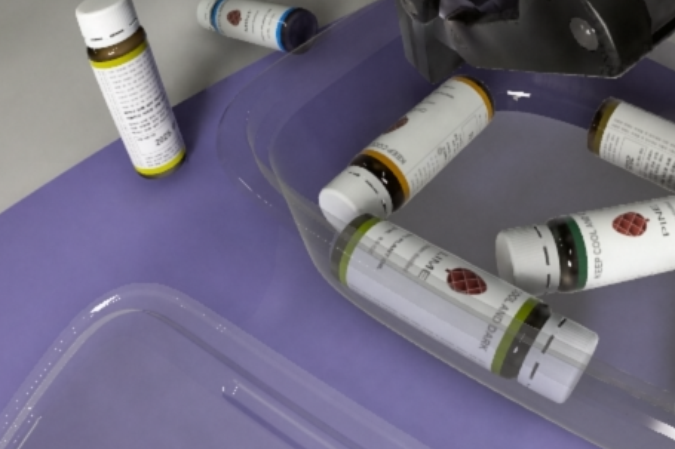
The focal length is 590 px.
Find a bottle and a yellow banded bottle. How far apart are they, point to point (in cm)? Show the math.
Bottle: at (432, 148), depth ≈ 20.2 cm
Yellow banded bottle: at (134, 82), depth ≈ 19.8 cm
Gap across the image ≈ 11.1 cm
Depth gap = 20.2 − 19.8 = 0.4 cm
Total distance = √(gap across the image² + depth gap²) = √(11.1² + 0.4²) = 11.1 cm
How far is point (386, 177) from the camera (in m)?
0.19
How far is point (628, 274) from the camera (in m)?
0.17
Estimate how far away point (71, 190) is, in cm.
23.2
